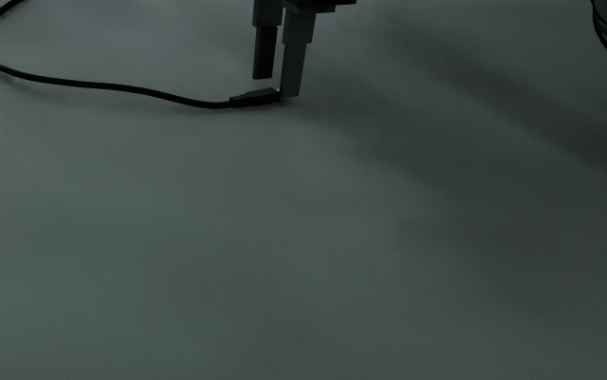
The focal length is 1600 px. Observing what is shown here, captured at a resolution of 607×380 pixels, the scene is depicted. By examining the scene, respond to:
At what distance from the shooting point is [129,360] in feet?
3.14

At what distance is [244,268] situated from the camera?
1.08m

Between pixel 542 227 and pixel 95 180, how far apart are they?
1.094 feet

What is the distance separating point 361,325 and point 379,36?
575 mm

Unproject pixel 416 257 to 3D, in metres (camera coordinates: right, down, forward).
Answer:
(0.079, 0.047, 1.113)

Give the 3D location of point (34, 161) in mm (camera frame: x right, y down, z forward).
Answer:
(-205, -22, 1214)

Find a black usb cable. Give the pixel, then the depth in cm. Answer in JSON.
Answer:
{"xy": [99, 85], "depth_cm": 131.6}

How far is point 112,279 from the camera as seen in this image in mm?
1049

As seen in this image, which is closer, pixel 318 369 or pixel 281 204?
pixel 318 369

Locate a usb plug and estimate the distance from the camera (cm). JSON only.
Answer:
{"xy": [245, 102], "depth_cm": 134.1}

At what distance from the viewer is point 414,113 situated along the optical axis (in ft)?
4.47

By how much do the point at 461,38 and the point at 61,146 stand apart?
0.48 meters

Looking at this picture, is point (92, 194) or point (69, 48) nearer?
point (92, 194)

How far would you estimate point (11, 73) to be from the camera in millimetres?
1346

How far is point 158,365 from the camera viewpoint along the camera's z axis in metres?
0.96

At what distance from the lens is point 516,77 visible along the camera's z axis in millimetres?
1466

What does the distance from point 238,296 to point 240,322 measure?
0.111 feet

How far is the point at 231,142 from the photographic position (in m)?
1.28

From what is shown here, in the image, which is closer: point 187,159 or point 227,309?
point 227,309
